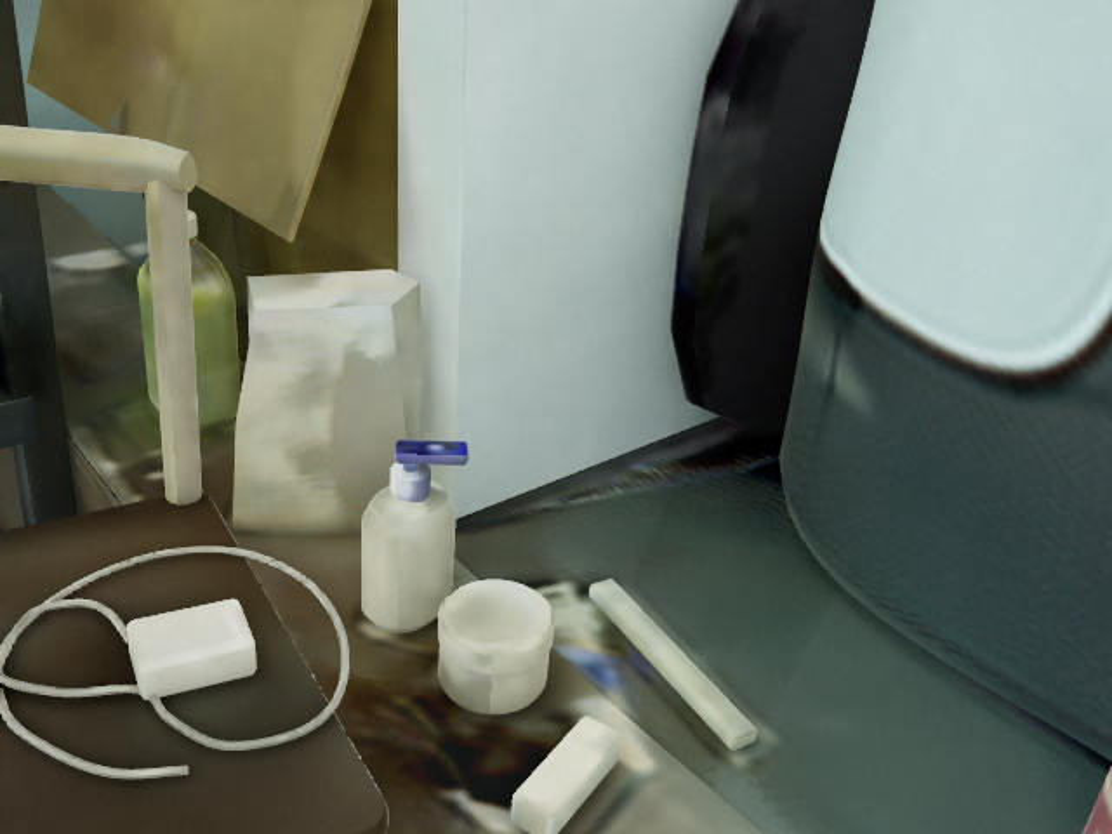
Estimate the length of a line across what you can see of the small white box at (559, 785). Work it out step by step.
Real size ≈ 9.4 cm
Opposite edges: (522, 828), (610, 728)
Size in the image = √((610 - 522)² + (828 - 728)²) = 133 px
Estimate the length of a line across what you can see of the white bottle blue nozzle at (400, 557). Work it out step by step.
Real size ≈ 7.1 cm
Opposite edges: (361, 557), (453, 557)
Size in the image = 453 - 361 = 92 px
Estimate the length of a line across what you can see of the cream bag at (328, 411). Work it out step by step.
Real size ≈ 22.1 cm
Opposite edges: (327, 529), (331, 273)
Size in the image = √((331 - 327)² + (529 - 273)²) = 256 px
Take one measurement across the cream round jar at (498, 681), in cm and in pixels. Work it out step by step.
Real size ≈ 7.7 cm
Opposite edges: (439, 678), (545, 685)
Size in the image = √((545 - 439)² + (685 - 678)²) = 106 px
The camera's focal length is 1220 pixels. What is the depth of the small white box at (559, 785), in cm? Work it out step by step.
Depth = focal length · real size / size in the image = 1220 · 9.4 / 133 = 86.2 cm
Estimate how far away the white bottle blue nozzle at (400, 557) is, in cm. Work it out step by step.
Depth = focal length · real size / size in the image = 1220 · 7.1 / 92 = 94.2 cm
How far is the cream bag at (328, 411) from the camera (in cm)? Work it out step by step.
Depth = focal length · real size / size in the image = 1220 · 22.1 / 256 = 105.3 cm
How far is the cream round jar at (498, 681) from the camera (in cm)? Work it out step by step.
Depth = focal length · real size / size in the image = 1220 · 7.7 / 106 = 88.6 cm
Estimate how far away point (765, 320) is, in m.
1.144
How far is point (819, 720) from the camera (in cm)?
90.5
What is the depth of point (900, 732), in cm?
90.1
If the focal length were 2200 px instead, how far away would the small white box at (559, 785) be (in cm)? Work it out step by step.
Depth = focal length · real size / size in the image = 2200 · 9.4 / 133 = 155.5 cm
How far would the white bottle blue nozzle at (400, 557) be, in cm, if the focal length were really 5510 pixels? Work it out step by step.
Depth = focal length · real size / size in the image = 5510 · 7.1 / 92 = 425.2 cm
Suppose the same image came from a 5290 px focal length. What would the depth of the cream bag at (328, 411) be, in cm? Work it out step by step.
Depth = focal length · real size / size in the image = 5290 · 22.1 / 256 = 456.7 cm
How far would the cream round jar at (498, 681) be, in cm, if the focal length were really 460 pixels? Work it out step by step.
Depth = focal length · real size / size in the image = 460 · 7.7 / 106 = 33.4 cm
